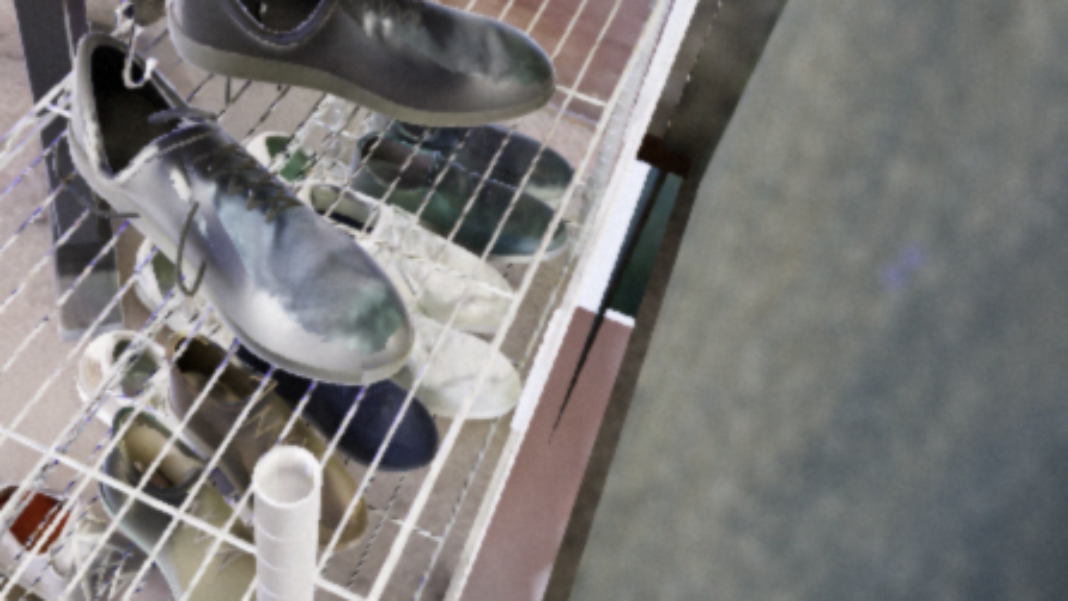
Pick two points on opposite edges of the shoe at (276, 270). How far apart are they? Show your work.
Real size ≈ 28.7 cm
Edges: (72, 90), (392, 373)
Size in the image = √((392 − 72)² + (373 − 90)²) = 427 px
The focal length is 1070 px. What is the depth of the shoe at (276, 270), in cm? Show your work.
Depth = focal length × real size / size in the image = 1070 × 28.7 / 427 = 71.9 cm
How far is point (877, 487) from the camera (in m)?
0.387
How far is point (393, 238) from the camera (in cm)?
123.8
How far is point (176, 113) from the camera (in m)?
0.694
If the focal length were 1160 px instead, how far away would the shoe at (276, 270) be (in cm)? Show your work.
Depth = focal length × real size / size in the image = 1160 × 28.7 / 427 = 78.0 cm
